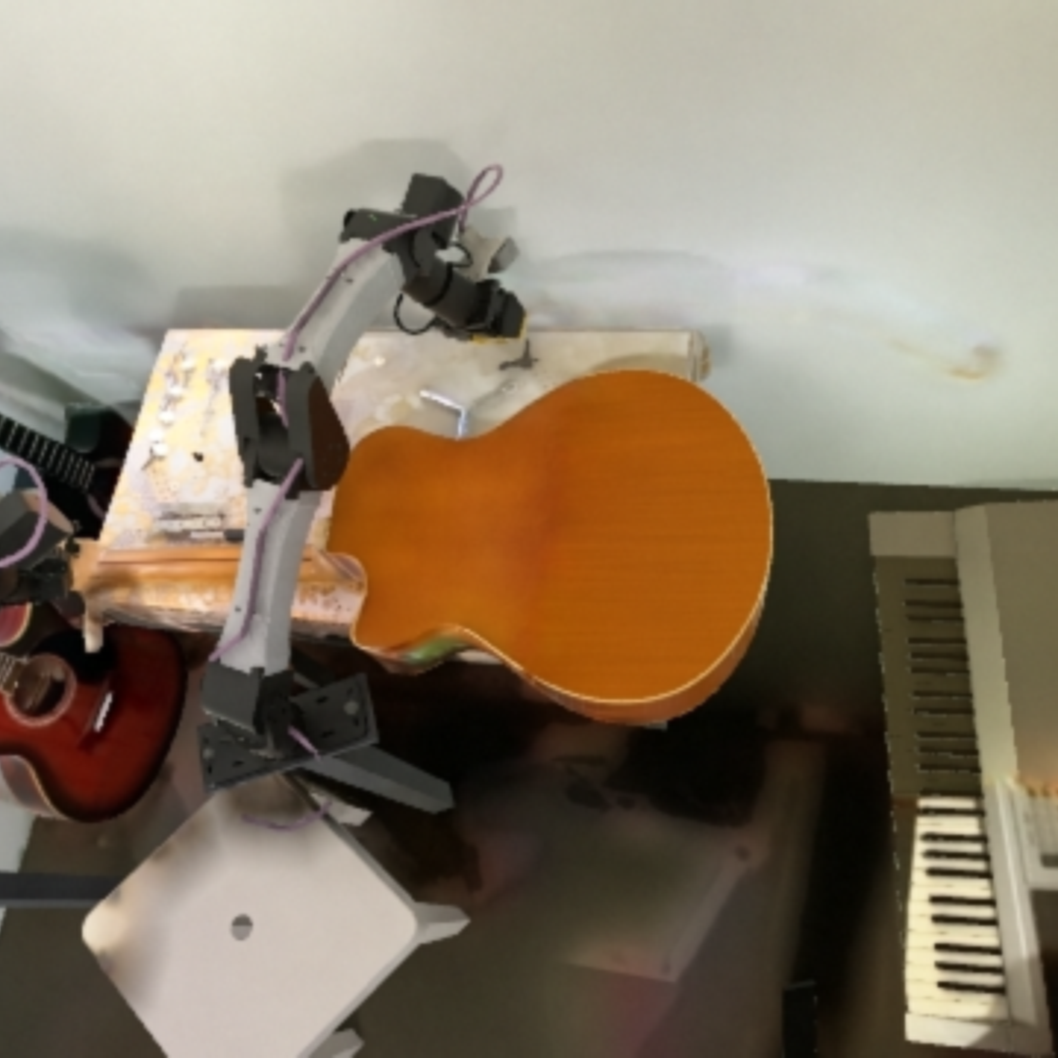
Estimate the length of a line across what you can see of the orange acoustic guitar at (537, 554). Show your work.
True size ≈ 33.2 cm
Endpoints: (511, 669), (580, 376)
Size in the image = √((580 − 511)² + (669 − 376)²) = 301 px
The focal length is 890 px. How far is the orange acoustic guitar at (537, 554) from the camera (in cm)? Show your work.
Depth = focal length × true size / size in the image = 890 × 33.2 / 301 = 98.2 cm
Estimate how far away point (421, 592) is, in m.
0.932
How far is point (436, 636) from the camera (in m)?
0.937
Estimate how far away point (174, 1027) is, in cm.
116.2
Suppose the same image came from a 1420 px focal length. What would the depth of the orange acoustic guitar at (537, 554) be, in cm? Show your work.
Depth = focal length × true size / size in the image = 1420 × 33.2 / 301 = 156.6 cm
